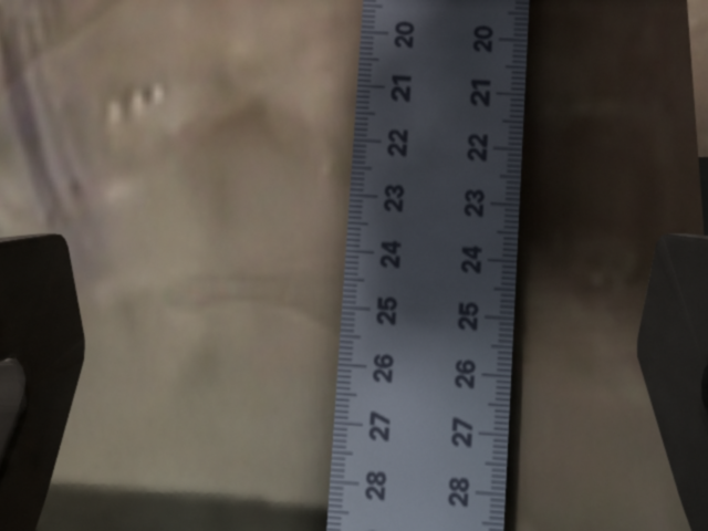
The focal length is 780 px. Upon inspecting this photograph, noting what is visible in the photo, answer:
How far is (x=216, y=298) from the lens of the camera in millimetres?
144

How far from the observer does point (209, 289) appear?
14.5 centimetres

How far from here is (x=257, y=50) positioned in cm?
14.8

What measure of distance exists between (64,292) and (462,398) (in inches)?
3.03

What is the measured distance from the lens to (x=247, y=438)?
142 mm

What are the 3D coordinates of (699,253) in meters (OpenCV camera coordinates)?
(0.030, -0.001, 0.069)

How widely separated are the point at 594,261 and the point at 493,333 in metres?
0.025

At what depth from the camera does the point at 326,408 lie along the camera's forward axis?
0.142 metres

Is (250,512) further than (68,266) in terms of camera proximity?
Yes

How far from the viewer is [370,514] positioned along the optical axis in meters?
0.133

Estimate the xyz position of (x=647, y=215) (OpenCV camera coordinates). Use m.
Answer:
(0.054, -0.009, 0.143)

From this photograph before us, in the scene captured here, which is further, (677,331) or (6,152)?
(6,152)

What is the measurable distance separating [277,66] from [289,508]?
82 mm

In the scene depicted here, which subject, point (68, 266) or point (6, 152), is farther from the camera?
point (6, 152)

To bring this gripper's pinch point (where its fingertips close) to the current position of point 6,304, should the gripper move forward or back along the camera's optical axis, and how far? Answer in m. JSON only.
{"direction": "back", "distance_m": 0.017}

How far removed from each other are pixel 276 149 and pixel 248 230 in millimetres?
16

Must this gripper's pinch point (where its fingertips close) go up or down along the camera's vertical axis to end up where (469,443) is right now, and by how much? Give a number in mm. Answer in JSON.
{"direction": "down", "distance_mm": 28}

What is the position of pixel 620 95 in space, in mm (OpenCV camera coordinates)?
(49, -32, 145)

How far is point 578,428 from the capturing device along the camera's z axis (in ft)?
0.462

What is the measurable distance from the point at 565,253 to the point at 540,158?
18 mm

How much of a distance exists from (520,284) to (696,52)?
37.09 inches

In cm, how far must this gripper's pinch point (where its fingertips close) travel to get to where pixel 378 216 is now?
5.8

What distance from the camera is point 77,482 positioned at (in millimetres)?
143

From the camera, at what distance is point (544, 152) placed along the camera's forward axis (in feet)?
0.475

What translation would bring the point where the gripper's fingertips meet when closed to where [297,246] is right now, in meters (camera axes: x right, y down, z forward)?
(-0.011, -0.007, 0.063)
